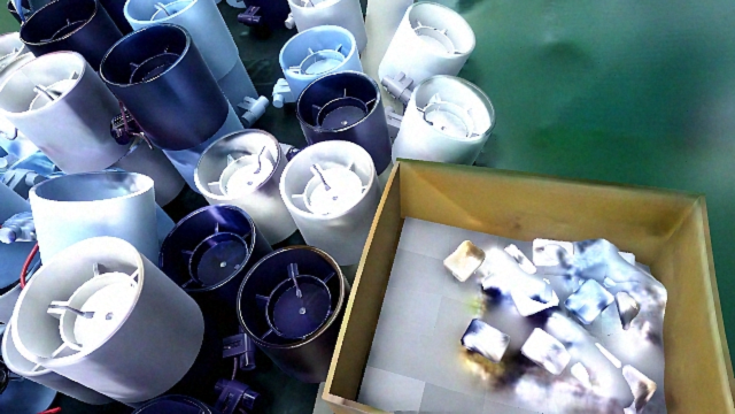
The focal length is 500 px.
Could you tell me how far apart pixel (118,108) and the white housing at (440,27) really are (millimeters)? Just the number. Answer: 239
Could you tell me how far apart the dark cylindrical housing at (175,102) and pixel (307,46) really are (millimeters)? Just the number. Answer: 125
Could you tell me how far apart pixel (343,332) and pixel (74,8) really are (millimeters)? Just the number. Answer: 310
Could you tell me how far apart pixel (23,346) and the open box at (450,193) really are (millimeters)? Just the number. Answer: 215
Could you tell me how far apart pixel (41,238) and pixel (428,216) really are (millimeters)? Just the number. Answer: 209
How far is the white housing at (440,27) from me, looking through this camera (millimeters)? Just the number. Answer: 389
How far is the dark cylindrical housing at (175,102) from me, looking through this camera (millimeters)? Just the number. Answer: 293
